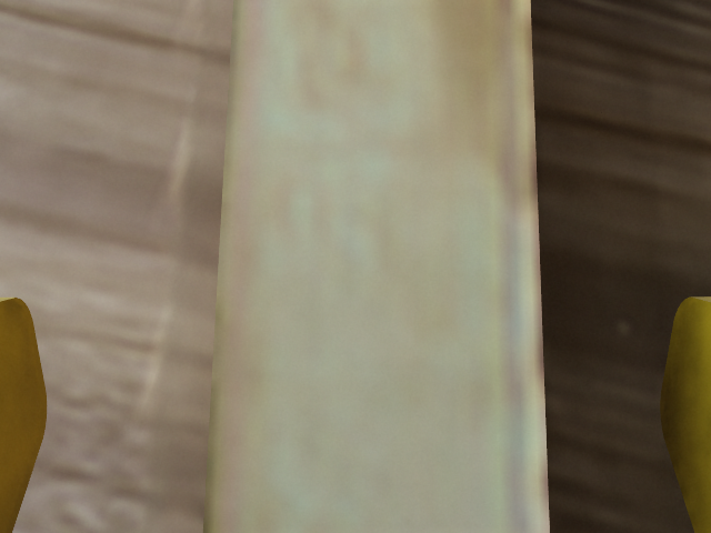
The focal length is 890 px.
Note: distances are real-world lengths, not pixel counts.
Between pixel <608, 404> and pixel <122, 13>, the distance is 126 millimeters.
Between pixel <642, 424> and pixel <4, 327>, the distance is 124 millimeters.
Between pixel <514, 133> and pixel <56, 171>, the distance is 130 millimeters.
From the lens, pixel <642, 424> is about 166 millimeters away.
From where the picture was taken, pixel <258, 384> is about 64 millimeters away.
Along the optical axis, pixel <608, 404> is offset behind pixel <4, 327> by 89 millimeters.
Relative to the camera, pixel <122, 13> sits at a depth of 186 millimeters.
